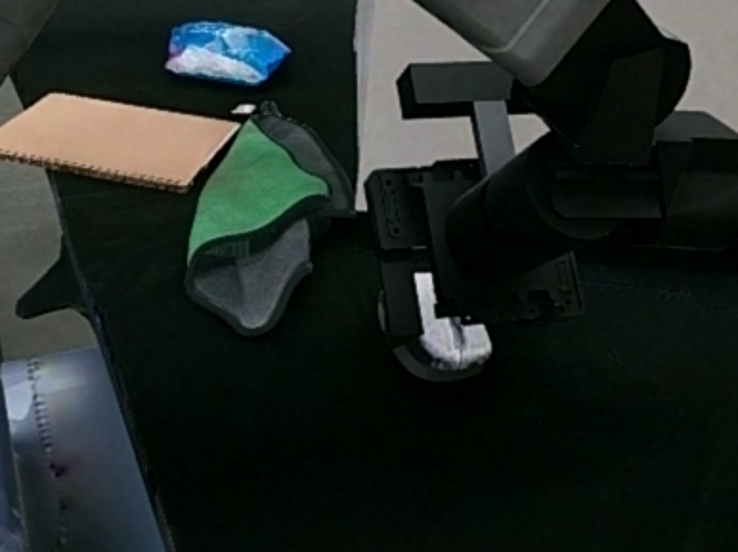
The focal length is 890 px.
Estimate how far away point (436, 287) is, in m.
0.51
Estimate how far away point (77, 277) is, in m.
0.69
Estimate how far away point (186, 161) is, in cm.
82.0
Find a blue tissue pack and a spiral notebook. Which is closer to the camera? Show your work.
Blue tissue pack: at (215, 58), depth ≈ 100.8 cm
Spiral notebook: at (71, 121), depth ≈ 88.2 cm
Compare the depths: 88.2 < 100.8
Closer: spiral notebook
